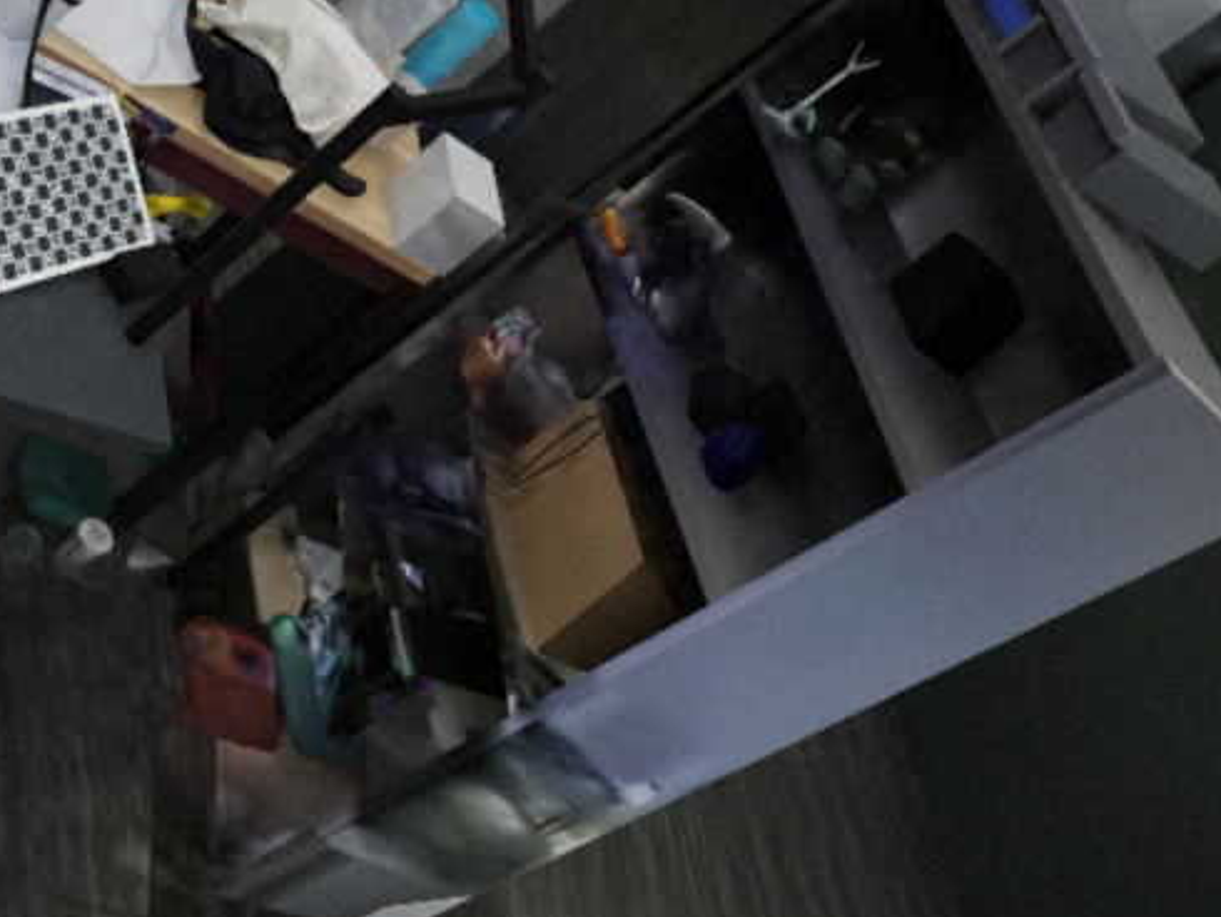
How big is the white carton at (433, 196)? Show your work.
Real size ≈ 19.6 cm
Edge pixels: (406, 165), (478, 246)
Size in pixels = √((478 − 406)² + (246 − 165)²) = 108 px
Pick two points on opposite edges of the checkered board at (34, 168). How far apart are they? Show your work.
Real size ≈ 20.0 cm
Edge pixels: (18, 109), (64, 272)
Size in pixels = √((64 − 18)² + (272 − 109)²) = 169 px
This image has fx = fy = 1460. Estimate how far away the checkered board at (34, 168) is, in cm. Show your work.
Distance = focal length × real size / size in pixels = 1460 × 20.0 / 169 = 172.8 cm
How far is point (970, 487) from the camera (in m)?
1.971
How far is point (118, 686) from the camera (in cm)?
285.5
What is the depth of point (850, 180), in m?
2.457
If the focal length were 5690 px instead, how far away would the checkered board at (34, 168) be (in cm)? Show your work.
Distance = focal length × real size / size in pixels = 5690 × 20.0 / 169 = 673.4 cm
